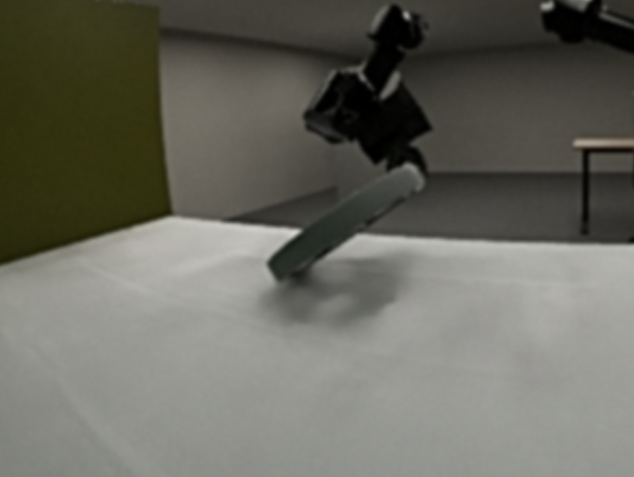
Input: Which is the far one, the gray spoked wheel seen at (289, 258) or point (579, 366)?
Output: The gray spoked wheel seen at (289, 258).
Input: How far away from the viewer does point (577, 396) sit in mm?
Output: Roughly 309 millimetres.
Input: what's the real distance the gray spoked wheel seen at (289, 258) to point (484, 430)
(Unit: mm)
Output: Roughly 342 millimetres.
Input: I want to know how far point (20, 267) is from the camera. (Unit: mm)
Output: Roughly 896 millimetres.
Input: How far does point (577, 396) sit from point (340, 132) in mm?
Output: Roughly 617 millimetres.
